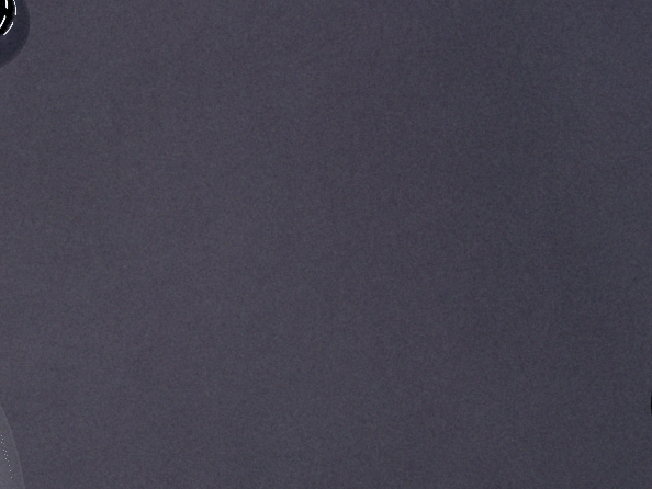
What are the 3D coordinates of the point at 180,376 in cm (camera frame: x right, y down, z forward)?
(-6.7, 6.1, 54.5)

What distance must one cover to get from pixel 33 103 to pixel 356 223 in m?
0.197

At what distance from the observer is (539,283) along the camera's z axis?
20.16 inches

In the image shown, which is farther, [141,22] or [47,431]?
[141,22]

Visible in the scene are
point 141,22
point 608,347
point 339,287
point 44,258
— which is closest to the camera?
point 608,347

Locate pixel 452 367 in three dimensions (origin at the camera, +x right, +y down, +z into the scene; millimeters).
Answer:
(55, 54, 509)

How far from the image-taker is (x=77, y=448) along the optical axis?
546 millimetres

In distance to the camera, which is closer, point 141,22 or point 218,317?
point 218,317

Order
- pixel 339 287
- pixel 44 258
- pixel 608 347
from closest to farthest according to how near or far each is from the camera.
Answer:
1. pixel 608 347
2. pixel 339 287
3. pixel 44 258

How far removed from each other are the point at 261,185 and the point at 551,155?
0.140 m

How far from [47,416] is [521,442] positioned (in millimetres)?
223

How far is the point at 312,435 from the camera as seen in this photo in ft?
1.692

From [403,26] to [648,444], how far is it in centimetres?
23.9

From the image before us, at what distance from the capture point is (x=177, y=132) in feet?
1.960

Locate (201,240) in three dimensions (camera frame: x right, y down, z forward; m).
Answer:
(-0.060, -0.002, 0.569)

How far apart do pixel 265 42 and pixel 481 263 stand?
171 millimetres

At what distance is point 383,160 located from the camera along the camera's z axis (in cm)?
55.8

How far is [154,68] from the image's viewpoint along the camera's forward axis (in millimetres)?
617

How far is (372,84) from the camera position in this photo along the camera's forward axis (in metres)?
0.575

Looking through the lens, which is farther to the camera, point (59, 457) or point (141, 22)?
point (141, 22)

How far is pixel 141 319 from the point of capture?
0.562 metres

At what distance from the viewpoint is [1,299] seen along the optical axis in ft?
1.932

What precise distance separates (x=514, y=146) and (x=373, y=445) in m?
0.153
